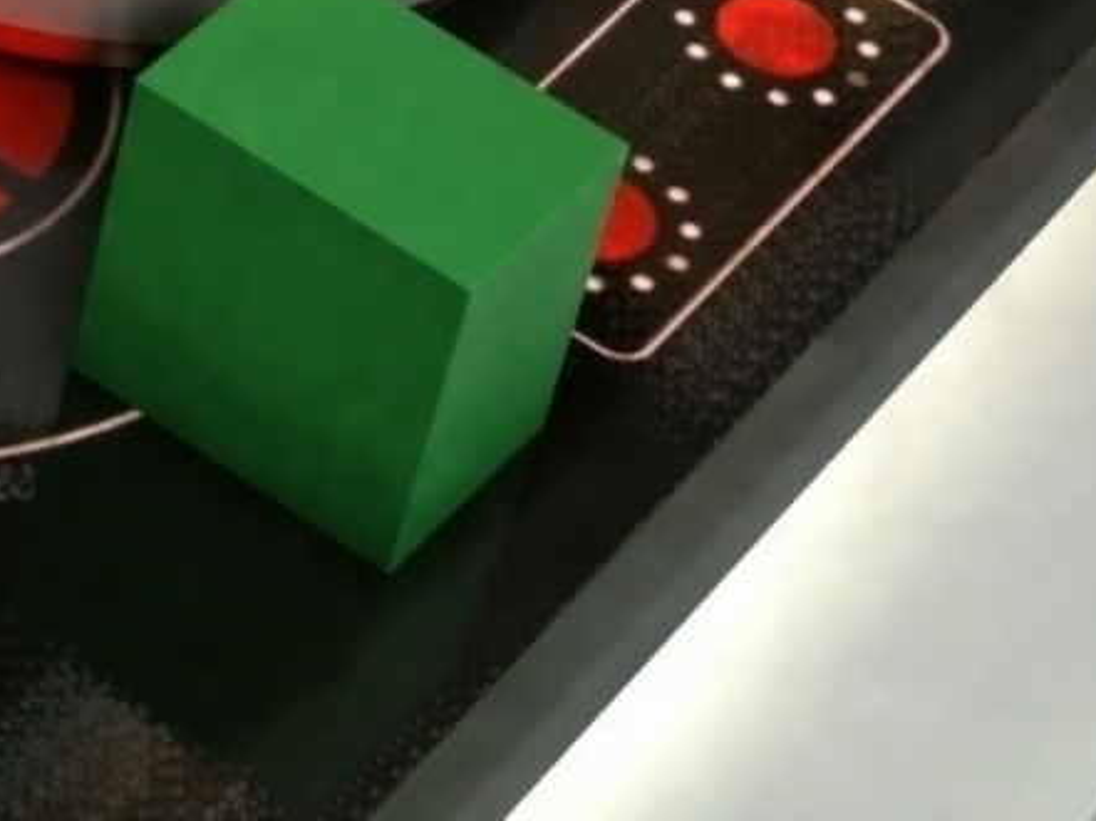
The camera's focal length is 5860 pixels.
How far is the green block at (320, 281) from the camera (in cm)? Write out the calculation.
Physical size ≈ 4.6 cm
Edge pixels: (211, 458), (467, 44)
Apparent size = sqrt((467 - 211)^2 + (458 - 44)^2) = 487 px
Depth = focal length * physical size / apparent size = 5860 * 4.6 / 487 = 55.4 cm
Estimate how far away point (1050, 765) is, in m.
0.545
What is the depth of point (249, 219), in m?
0.528
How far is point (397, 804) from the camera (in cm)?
52.2
